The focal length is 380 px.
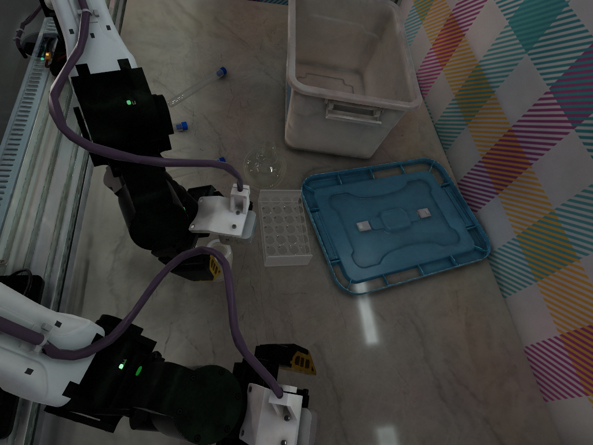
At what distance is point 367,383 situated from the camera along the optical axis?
1.867 feet

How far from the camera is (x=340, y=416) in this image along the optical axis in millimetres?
539

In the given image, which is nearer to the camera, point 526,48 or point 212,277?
point 212,277

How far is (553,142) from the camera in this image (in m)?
0.602

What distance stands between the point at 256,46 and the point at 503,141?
23.24 inches

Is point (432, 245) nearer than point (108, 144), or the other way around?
point (108, 144)

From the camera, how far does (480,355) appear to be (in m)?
0.629

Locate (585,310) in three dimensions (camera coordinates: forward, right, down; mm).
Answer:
(549, 419, 128)

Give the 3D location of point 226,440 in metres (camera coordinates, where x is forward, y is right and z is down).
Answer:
(0.407, -0.075, 0.234)

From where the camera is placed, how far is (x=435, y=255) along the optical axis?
0.704 meters

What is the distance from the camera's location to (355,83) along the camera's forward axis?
0.913 meters

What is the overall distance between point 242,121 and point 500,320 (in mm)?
617

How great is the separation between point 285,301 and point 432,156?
48.3 centimetres

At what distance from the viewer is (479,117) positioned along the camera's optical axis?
764 mm

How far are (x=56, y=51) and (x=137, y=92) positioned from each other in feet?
1.730

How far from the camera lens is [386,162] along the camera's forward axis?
80.6 cm

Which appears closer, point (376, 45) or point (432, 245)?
point (432, 245)
